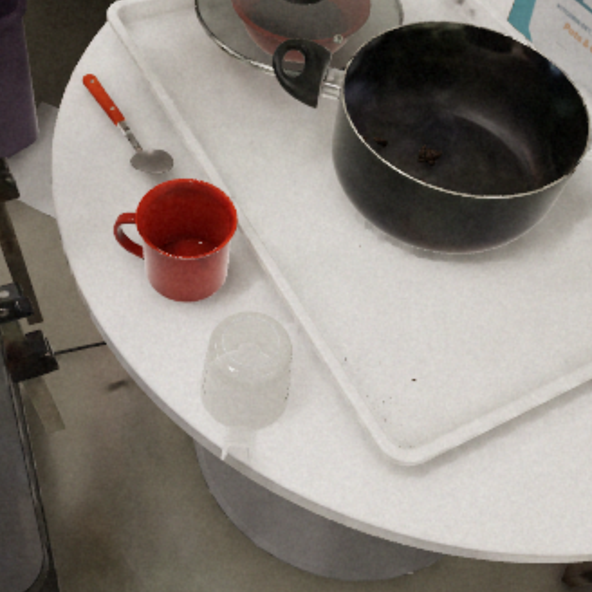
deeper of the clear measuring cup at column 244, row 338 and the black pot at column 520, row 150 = the black pot
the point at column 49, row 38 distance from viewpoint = 2.04 m
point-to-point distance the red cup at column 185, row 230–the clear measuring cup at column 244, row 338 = 0.18 m
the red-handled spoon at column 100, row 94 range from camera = 0.86 m
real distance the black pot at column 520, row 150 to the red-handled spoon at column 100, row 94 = 0.47 m
